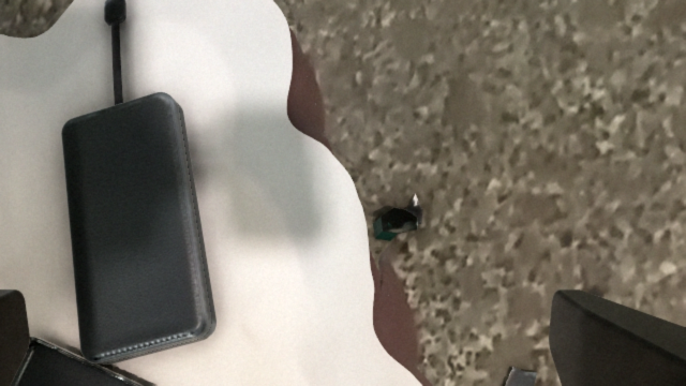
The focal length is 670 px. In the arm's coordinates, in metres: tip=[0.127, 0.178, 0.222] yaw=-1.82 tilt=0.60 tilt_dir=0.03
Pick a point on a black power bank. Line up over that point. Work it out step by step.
Black power bank: pixel (157, 272)
Spot straight below the gripper: (412, 379)
Error right in the picture ~ -0.128 m
Error up in the picture ~ 0.052 m
Picture right, in the arm's axes = (cos(yaw), sin(yaw)) = (cos(-1.82), sin(-1.82)) = (-0.247, -0.969)
Picture up, in the arm's axes = (-sin(yaw), cos(yaw)) = (0.969, -0.247)
Move = error right * picture right + error up * picture up = -0.128 * (-0.247, -0.969) + 0.052 * (0.969, -0.247) = (0.082, 0.111) m
Target = tip + move = (0.127, 0.178) + (0.082, 0.111) = (0.209, 0.289) m
Length of the move = sqrt(0.082**2 + 0.111**2) = 0.138 m
Lined up before moving (within 0.02 m)? 0.138 >= 0.02, so no
